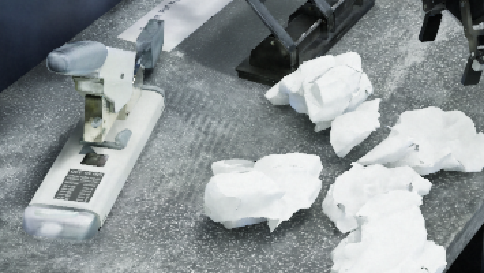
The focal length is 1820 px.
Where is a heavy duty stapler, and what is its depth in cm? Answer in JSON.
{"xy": [101, 126], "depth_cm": 209.9}
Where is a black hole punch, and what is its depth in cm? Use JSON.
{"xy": [263, 68], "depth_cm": 232.3}
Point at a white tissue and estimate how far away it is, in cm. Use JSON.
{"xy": [423, 145], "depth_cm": 211.9}
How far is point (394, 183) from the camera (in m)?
2.058
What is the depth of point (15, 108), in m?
2.266
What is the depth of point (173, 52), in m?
2.390
